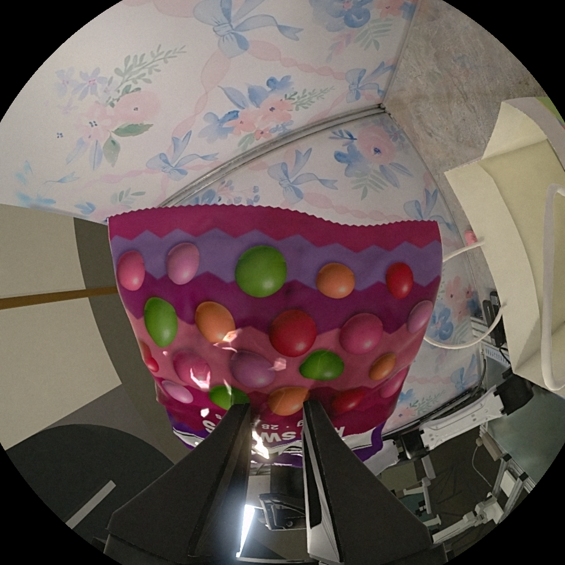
farther one between the point at column 222, row 323 and the point at column 394, row 86: point at column 394, row 86
distance from the purple snack bag located at column 279, row 319 to the point at column 314, row 344 (centimetres): 1.4
the point at column 314, row 344 camera range (centimetres): 6.8
the purple snack bag located at column 279, row 319 camera range (centimetres): 6.6
